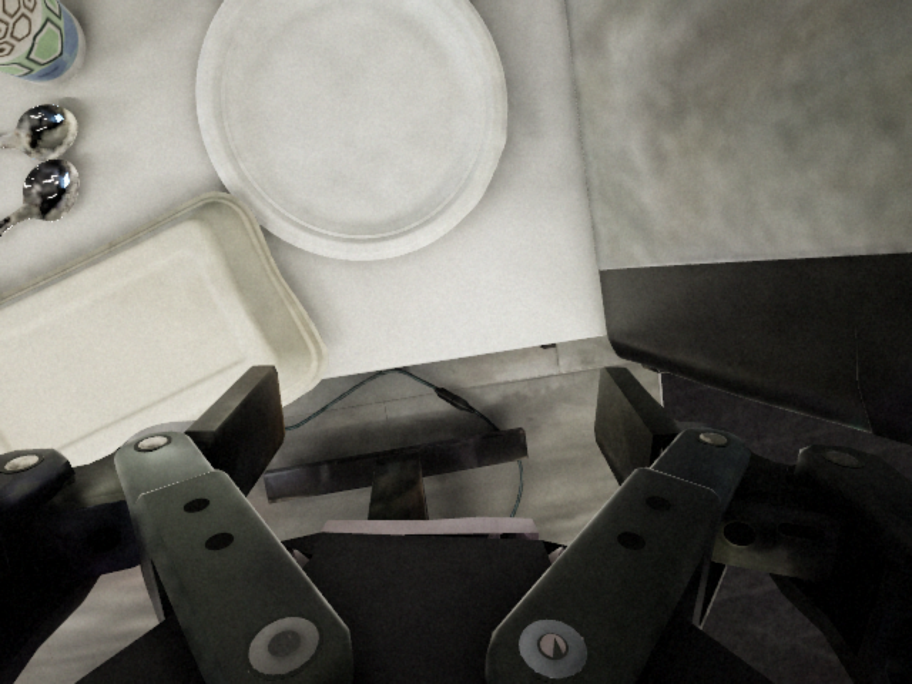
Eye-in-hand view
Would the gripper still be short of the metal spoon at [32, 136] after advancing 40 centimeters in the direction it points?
Nope
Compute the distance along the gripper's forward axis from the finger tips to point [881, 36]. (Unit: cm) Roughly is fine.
About 5 centimeters
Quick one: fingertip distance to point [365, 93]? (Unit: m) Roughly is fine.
About 0.33 meters
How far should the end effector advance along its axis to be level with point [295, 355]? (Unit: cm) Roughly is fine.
About 19 centimeters
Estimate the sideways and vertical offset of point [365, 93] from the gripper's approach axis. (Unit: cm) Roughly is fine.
Left by 7 centimeters, then up by 11 centimeters
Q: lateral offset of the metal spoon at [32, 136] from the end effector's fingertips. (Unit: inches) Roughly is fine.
Left by 12 inches
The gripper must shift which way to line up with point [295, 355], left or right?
Left
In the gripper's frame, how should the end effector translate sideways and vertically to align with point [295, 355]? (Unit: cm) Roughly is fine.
Left by 11 centimeters, then down by 6 centimeters
